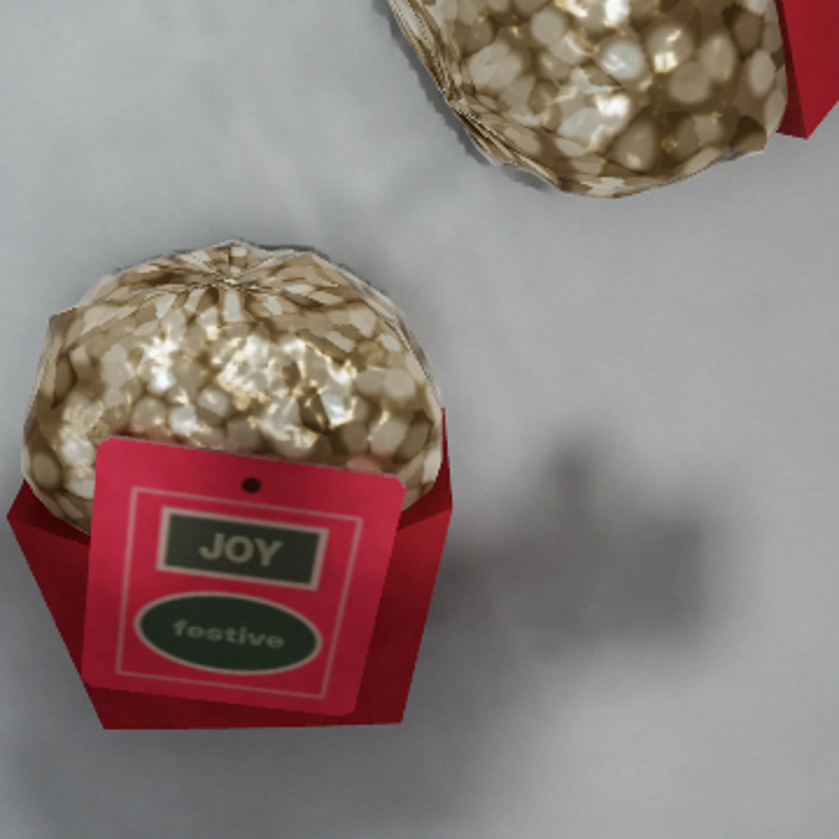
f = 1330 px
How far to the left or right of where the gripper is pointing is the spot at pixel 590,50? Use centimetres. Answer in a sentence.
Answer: The horizontal offset in the image from the tool tip to the spot at pixel 590,50 is 2.9 cm right.
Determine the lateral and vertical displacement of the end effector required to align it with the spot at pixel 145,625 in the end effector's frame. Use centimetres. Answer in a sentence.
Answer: To center the spot at pixel 145,625 on the tool axis, the gripper moves 4.3 cm left and 5.0 cm down.
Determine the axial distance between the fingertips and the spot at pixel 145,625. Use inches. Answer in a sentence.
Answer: In the gripper's forward direction, the gap from the tips to the spot at pixel 145,625 measures 3.8 in.
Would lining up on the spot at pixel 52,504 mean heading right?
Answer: No
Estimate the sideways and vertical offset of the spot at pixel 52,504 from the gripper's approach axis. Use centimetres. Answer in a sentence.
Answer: To center the spot at pixel 52,504 on the tool axis, the gripper moves 5.8 cm left and 2.7 cm down.
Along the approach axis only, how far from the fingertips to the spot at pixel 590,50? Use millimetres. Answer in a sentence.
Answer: The axial distance from the jaws to the spot at pixel 590,50 is 99 mm.
